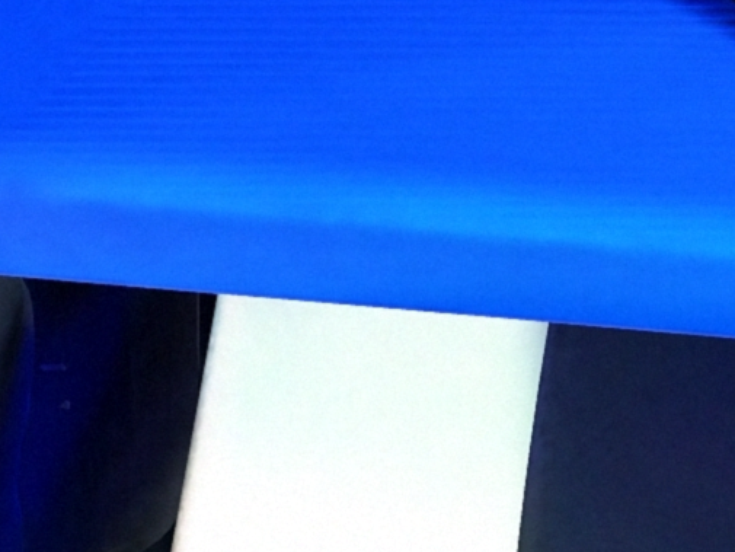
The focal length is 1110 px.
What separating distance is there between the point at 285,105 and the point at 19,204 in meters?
0.059

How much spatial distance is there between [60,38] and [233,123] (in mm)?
55

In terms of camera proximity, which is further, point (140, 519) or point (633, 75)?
point (140, 519)

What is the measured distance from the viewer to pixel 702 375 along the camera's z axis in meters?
0.244

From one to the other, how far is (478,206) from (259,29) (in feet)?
0.333

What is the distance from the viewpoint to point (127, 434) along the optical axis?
31.63 inches

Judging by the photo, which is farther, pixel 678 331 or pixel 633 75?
pixel 633 75

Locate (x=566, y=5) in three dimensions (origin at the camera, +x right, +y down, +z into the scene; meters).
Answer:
(0.054, -0.073, 0.301)

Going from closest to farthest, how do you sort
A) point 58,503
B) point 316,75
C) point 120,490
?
1. point 316,75
2. point 58,503
3. point 120,490

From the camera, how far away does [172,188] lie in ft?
0.585

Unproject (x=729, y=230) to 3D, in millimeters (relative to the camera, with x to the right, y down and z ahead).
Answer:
(58, -7, 177)

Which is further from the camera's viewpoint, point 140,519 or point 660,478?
point 140,519

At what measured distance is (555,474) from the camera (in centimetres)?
24.7

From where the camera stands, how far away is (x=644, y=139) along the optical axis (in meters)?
0.212

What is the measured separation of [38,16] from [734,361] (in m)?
0.167

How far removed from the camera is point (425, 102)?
0.223 metres

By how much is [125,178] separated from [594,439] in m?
0.122

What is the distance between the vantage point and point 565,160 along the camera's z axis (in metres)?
0.200

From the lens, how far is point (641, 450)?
0.245 meters

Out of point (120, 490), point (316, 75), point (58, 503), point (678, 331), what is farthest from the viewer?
point (120, 490)

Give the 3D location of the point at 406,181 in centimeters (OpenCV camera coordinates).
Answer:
(0.7, -1.6, 18.7)

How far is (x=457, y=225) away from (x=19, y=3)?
0.113m

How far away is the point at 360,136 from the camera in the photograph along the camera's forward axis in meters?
0.204
